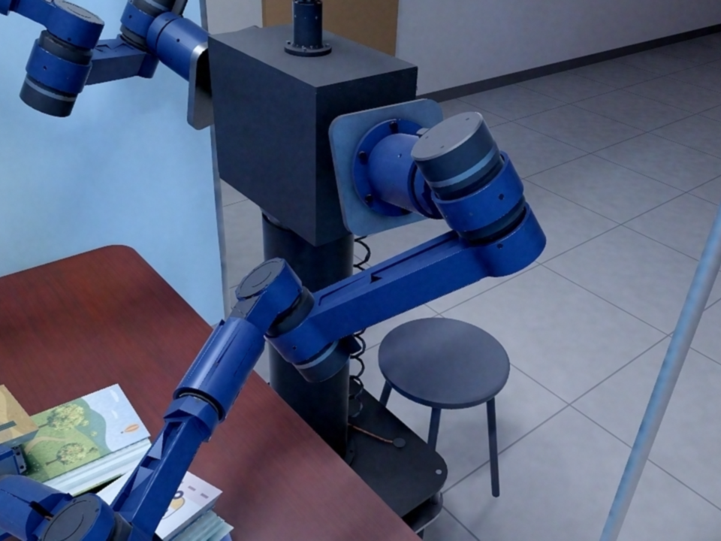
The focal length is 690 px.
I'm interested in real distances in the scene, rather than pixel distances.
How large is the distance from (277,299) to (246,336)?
0.247 ft

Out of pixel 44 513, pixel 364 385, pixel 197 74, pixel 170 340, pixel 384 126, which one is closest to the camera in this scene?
pixel 44 513

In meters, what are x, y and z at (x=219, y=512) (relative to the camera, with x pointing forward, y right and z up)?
(0.937, -0.190, -0.326)

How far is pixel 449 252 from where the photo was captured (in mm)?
778

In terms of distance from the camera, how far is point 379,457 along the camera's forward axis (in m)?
1.502

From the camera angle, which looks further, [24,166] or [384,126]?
[24,166]

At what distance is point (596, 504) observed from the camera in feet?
6.132

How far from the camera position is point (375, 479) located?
57.11 inches

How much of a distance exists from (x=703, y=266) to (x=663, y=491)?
4.630 ft

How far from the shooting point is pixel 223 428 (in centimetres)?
106.5

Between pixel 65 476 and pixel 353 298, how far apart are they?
0.454 meters

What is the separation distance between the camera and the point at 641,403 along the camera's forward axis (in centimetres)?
221.0

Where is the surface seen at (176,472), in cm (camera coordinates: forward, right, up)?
(65.9, -17.4, -19.1)

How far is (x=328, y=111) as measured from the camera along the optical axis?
92.5 cm

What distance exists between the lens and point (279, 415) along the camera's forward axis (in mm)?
1093

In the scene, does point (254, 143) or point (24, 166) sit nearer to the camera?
point (254, 143)

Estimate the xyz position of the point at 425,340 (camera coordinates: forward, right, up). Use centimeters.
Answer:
(171.1, 16.2, -17.3)

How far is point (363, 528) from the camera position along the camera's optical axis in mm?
922

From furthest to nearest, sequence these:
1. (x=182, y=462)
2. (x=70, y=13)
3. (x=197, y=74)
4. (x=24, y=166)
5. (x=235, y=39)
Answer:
(x=24, y=166) → (x=197, y=74) → (x=235, y=39) → (x=70, y=13) → (x=182, y=462)

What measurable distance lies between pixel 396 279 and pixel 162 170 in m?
0.889

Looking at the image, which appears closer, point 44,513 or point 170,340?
point 44,513

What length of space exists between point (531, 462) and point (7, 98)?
5.241 feet

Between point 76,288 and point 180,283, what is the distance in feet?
1.137
